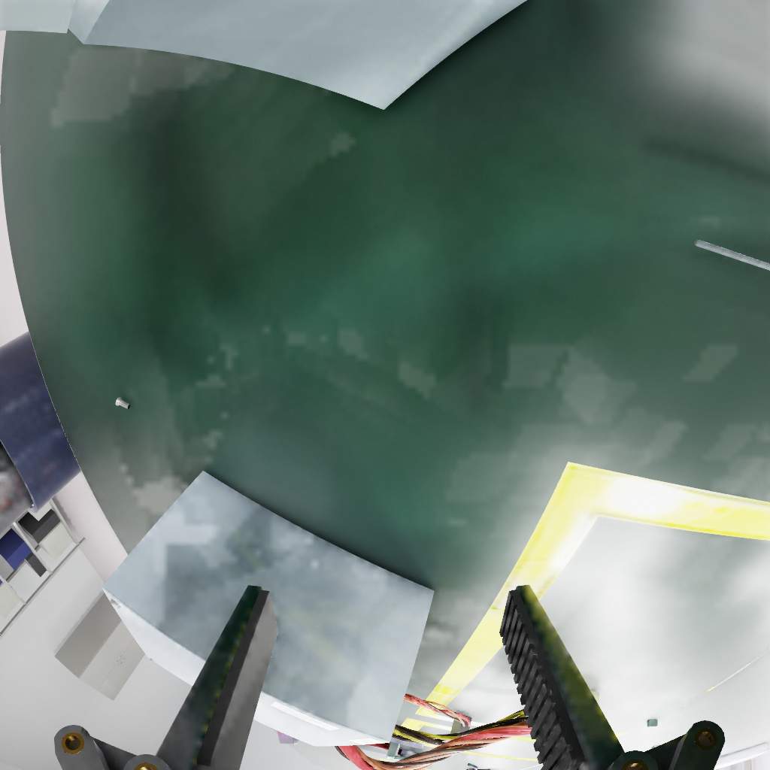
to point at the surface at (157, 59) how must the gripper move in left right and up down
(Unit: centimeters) left by 8.7 centimeters, up by 19.5 centimeters
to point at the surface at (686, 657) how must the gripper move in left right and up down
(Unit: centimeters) right by 21.2 centimeters, down by 12.9 centimeters
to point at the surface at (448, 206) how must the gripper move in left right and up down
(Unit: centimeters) right by 1.6 centimeters, up by 12.3 centimeters
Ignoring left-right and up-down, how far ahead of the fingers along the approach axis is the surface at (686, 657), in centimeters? ~2.4 centimeters
